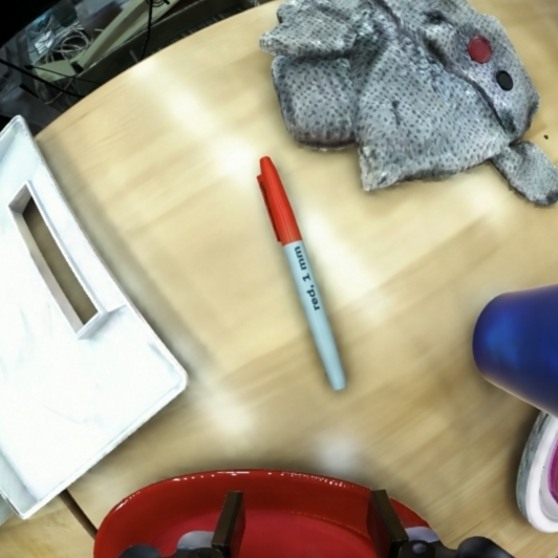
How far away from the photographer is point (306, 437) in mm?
190

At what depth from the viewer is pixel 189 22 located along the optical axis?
3.810 feet

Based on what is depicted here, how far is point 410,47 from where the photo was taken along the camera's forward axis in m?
0.173

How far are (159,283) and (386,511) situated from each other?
0.170m

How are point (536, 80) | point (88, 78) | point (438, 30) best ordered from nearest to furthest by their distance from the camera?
point (438, 30)
point (536, 80)
point (88, 78)

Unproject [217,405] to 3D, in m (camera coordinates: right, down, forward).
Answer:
(-0.037, 0.076, 0.192)

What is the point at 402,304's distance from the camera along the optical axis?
0.193 meters

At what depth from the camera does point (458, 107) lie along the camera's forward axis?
7.14 inches

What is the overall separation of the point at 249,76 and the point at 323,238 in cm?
12.6

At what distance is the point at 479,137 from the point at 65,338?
0.306m

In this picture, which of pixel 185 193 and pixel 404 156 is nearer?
pixel 404 156

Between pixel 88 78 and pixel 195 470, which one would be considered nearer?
pixel 195 470

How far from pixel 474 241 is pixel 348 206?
88 mm

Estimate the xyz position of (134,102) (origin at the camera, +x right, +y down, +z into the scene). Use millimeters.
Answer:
(-105, -126, 205)

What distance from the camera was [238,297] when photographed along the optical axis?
0.196 m

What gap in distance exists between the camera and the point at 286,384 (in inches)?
7.57

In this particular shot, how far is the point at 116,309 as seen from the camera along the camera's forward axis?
17.9cm
